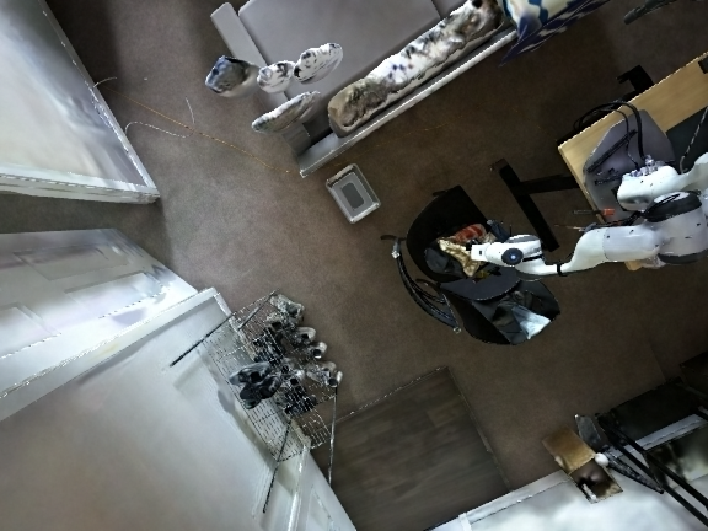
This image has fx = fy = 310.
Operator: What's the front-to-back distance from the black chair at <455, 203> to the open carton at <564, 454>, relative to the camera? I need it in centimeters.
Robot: 58 cm.
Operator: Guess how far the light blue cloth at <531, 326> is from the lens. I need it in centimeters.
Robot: 179 cm.
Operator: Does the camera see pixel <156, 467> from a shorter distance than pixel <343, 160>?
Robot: Yep.
